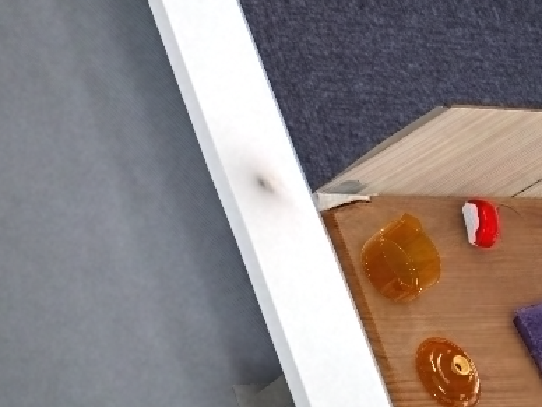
How far off is the point at (95, 325) from whoever took this picture?
A: 532 cm
B: 279 cm
Answer: B
Find the distance between the transparent orange lid at (446, 361) and the transparent orange container at (386, 259).
A: 7 cm
B: 13 cm
C: 3 cm
D: 2 cm
Answer: B
Give me the range from the camera to the transparent orange lid at (446, 361).
A: 304 cm
B: 160 cm
Answer: A
Depth to the transparent orange container at (386, 259), please.
A: 109 cm
B: 303 cm
C: 182 cm
D: 66 cm
Answer: B
For this image, determine the depth of the point at (180, 346).
A: 284 cm
B: 524 cm
Answer: A
Give the depth of the point at (41, 87) relative to the camera.
A: 563 cm
B: 291 cm
Answer: B
From where the camera stands, is the point at (525, 230) or the point at (38, 245) closer?
A: the point at (525, 230)
B: the point at (38, 245)
Answer: B
